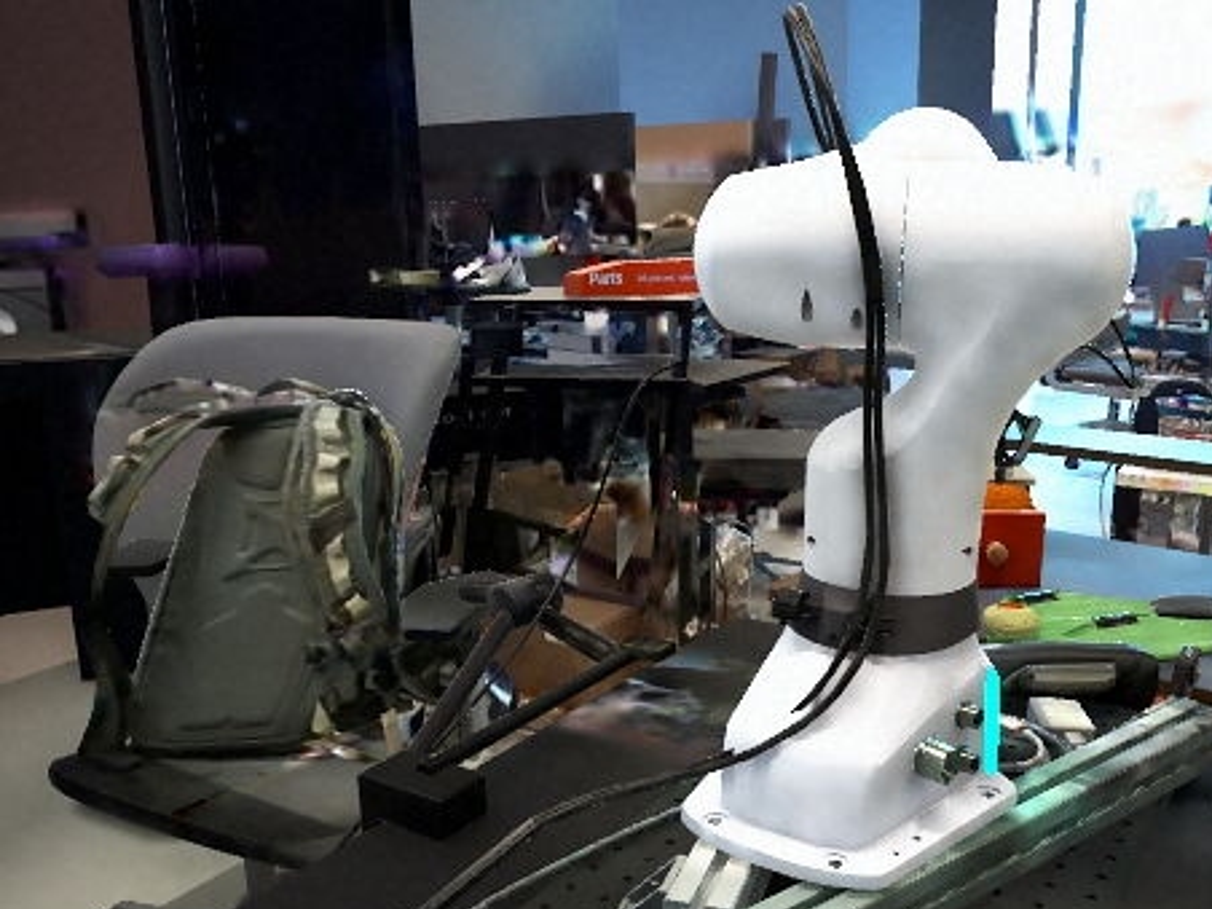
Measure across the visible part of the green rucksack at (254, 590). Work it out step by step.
True size ≈ 45.3 cm
Edges: (246, 407), (262, 748)
Size in the image = √((262 − 246)² + (748 − 407)²) = 341 px
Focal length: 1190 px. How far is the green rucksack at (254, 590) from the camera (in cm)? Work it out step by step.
Distance from the camera = focal length × true size / size in the image = 1190 × 45.3 / 341 = 158.1 cm
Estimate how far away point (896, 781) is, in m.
0.69
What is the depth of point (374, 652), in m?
1.61
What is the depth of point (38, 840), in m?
2.26
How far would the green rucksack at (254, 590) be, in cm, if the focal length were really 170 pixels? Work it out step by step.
Distance from the camera = focal length × true size / size in the image = 170 × 45.3 / 341 = 22.6 cm
